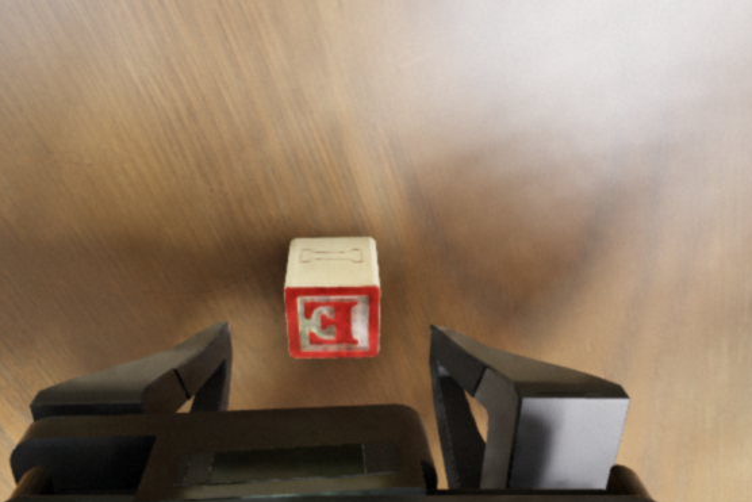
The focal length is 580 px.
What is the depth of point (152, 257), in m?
0.211
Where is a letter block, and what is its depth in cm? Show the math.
Pixel: (346, 324)
Opposite edges: (332, 238), (332, 356)
Apparent span = 356 − 238 = 118 px
Real span ≈ 4.1 cm
Distance from the camera = focal length × real span / apparent span = 580 × 4.1 / 118 = 20.2 cm
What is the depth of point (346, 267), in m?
0.190
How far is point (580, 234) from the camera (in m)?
0.206
